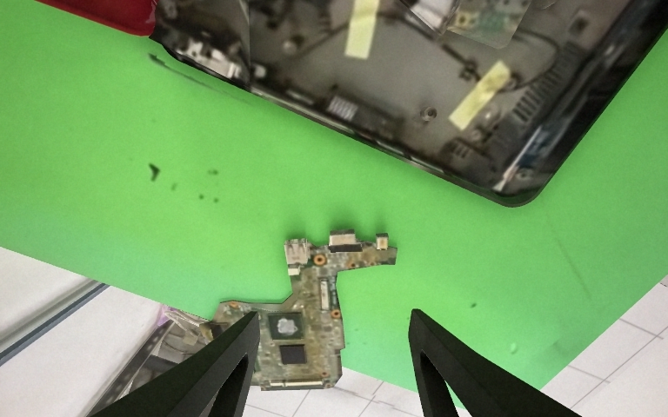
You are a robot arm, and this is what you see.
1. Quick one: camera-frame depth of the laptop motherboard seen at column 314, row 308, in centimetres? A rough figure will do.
18
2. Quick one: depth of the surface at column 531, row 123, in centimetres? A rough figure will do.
13
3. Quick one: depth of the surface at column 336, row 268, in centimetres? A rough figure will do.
17
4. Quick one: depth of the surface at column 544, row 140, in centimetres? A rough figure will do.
13
